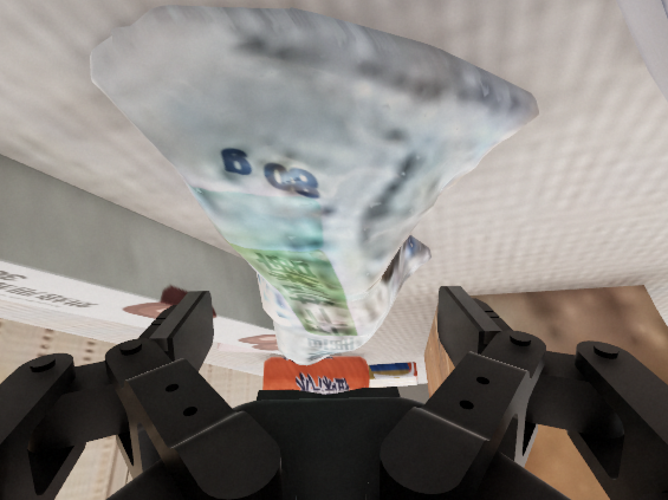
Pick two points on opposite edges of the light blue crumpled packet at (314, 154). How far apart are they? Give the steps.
Physical size ≈ 9.7 cm
Endpoints: (137, 20), (413, 229)
Size in the image = sqrt((413 - 137)^2 + (229 - 20)^2) = 346 px
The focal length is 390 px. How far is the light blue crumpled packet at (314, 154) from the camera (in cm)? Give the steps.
Depth = focal length * physical size / size in the image = 390 * 9.7 / 346 = 10.9 cm
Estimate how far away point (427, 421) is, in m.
0.06
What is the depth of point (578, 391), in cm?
9.3
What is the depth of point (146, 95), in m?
0.09
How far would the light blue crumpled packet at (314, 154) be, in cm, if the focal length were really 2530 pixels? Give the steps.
Depth = focal length * physical size / size in the image = 2530 * 9.7 / 346 = 70.9 cm
